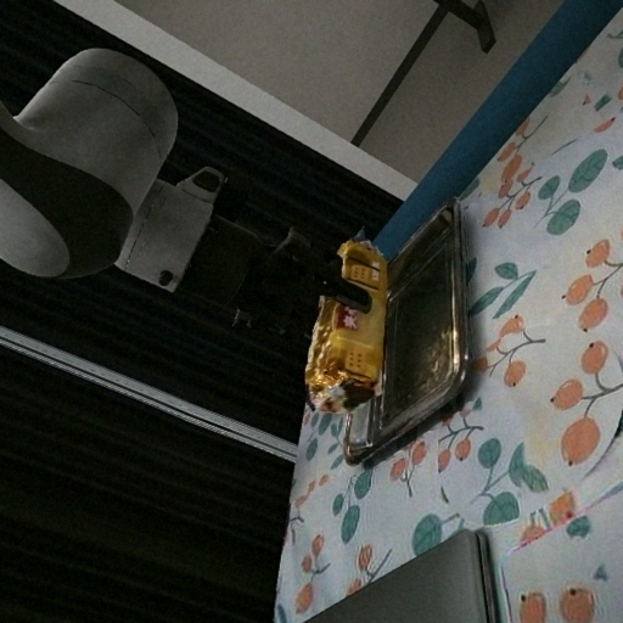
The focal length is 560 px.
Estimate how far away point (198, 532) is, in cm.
80.5
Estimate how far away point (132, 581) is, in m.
0.694
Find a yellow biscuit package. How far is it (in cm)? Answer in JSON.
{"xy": [357, 349], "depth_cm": 49.8}
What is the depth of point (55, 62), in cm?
90.3
